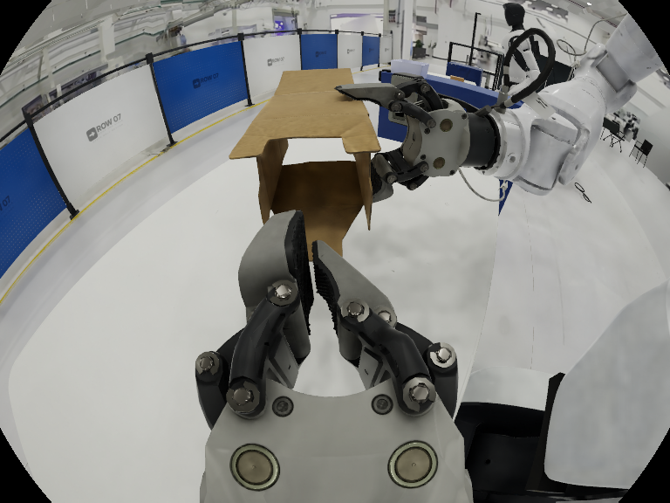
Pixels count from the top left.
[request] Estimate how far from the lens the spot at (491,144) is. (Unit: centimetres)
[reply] 20.2 cm.
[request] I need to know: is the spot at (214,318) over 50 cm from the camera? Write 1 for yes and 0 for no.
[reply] 0
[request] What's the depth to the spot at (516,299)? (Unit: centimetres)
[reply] 110.2 cm.
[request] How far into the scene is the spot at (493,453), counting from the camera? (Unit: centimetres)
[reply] 47.1 cm.
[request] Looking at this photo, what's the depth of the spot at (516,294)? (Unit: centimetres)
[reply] 112.0 cm.
